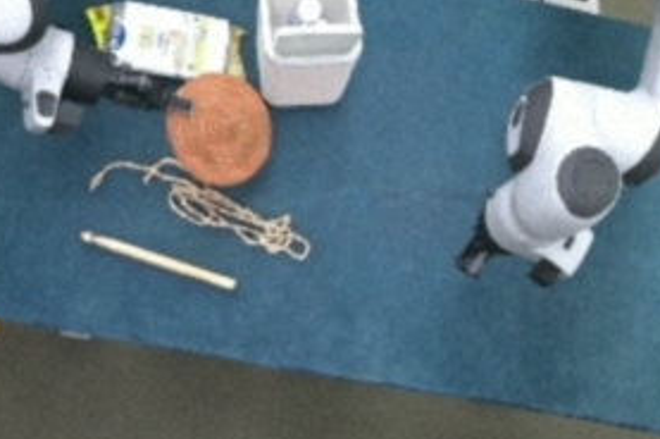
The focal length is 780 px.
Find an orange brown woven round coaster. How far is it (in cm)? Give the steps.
Location: (229, 146)
Edges: (219, 72), (219, 186)
Span in the image = 186 - 72 = 114 px
Actual span ~ 16.1 cm
Depth = focal length * actual span / span in the image = 780 * 16.1 / 114 = 110.2 cm
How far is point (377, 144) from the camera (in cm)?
127.0
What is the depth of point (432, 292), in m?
1.228
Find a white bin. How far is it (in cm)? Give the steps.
Location: (322, 60)
Edges: (257, 40), (361, 40)
Span in the image = 361 - 257 = 104 px
Actual span ~ 14.9 cm
Depth = focal length * actual span / span in the image = 780 * 14.9 / 104 = 111.8 cm
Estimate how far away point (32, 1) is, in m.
0.812
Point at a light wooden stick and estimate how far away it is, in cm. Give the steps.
Location: (229, 285)
Edges: (81, 234), (235, 286)
Span in the image = sqrt((235 - 81)**2 + (286 - 234)**2) = 163 px
Actual span ~ 23.7 cm
Depth = focal length * actual span / span in the image = 780 * 23.7 / 163 = 113.4 cm
